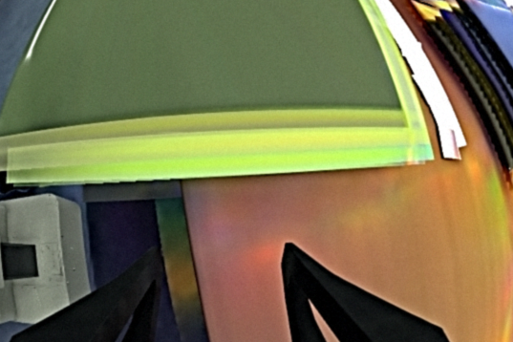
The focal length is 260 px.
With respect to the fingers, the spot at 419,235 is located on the right.
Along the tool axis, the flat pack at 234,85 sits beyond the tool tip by 87 mm.
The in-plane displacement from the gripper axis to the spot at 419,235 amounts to 189 mm to the right and 60 mm down.
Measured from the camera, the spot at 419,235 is 195 mm away.
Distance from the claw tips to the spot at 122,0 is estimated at 222 mm.
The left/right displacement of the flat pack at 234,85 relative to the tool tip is 9 mm to the right.
